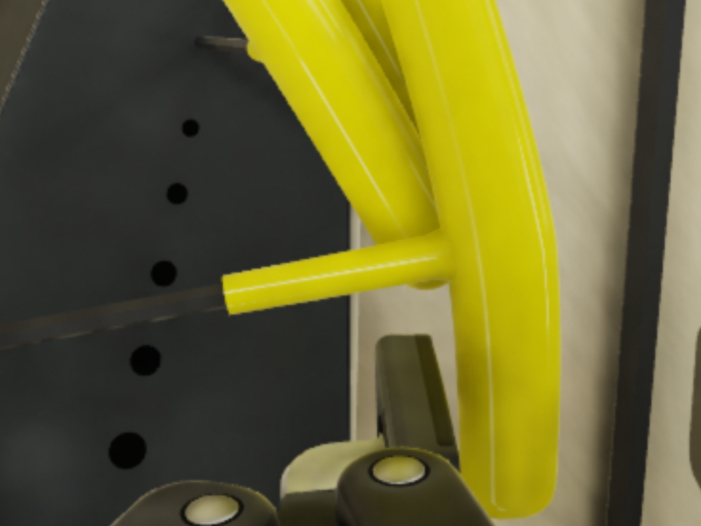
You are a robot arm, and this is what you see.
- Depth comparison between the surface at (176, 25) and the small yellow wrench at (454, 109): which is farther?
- The farther one is the surface at (176, 25).
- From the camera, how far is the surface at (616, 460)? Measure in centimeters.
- Approximately 34.2 centimeters.
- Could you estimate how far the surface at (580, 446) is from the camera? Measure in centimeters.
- Its depth is about 34.6 centimeters.
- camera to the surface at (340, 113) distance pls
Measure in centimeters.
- About 16.3 centimeters from the camera.
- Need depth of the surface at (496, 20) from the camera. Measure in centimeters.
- Its depth is about 15.7 centimeters.
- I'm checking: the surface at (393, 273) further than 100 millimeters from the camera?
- Yes
